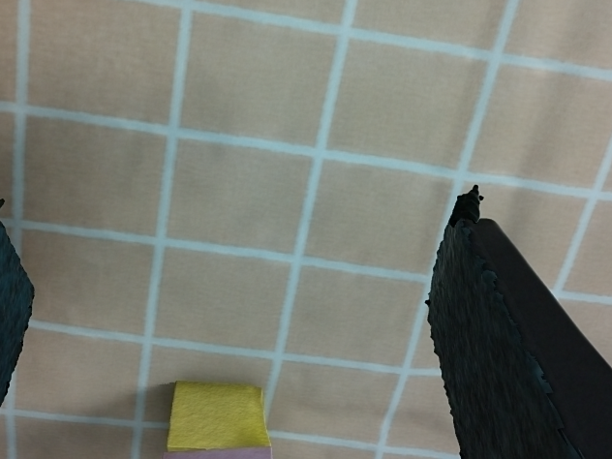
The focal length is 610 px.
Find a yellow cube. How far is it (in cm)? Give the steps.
Position in the image: (230, 406)
Edge pixels: (170, 416), (264, 411)
Size in pixels = √((264 - 170)² + (416 - 411)²) = 94 px
Actual size ≈ 3.3 cm
Depth = focal length × actual size / size in pixels = 610 × 3.3 / 94 = 21.4 cm
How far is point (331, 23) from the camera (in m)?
0.182
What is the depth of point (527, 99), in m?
0.192
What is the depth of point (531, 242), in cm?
20.9
